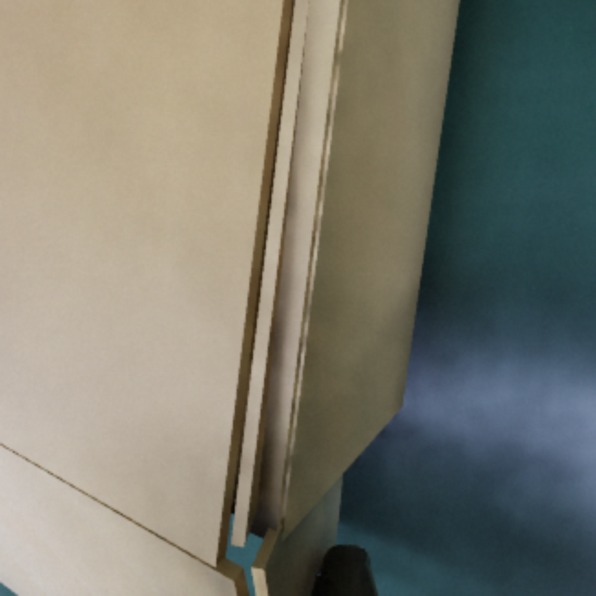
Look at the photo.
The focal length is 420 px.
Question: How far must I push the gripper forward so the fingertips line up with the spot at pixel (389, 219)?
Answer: about 14 mm

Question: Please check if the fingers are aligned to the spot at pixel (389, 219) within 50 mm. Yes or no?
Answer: no

